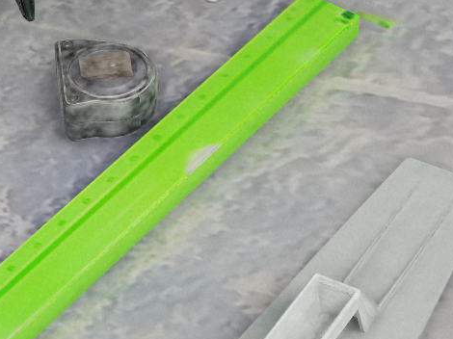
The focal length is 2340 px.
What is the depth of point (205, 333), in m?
1.450
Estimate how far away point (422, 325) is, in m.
1.447
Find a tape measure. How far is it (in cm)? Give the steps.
Pixel: (90, 87)
Endpoints: (58, 91), (158, 83)
Apparent size = sqrt((158 - 58)^2 + (91 - 83)^2) = 100 px
Real size ≈ 6.8 cm
Depth = focal length * real size / apparent size = 2340 * 6.8 / 100 = 159.1 cm
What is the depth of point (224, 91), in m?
1.591
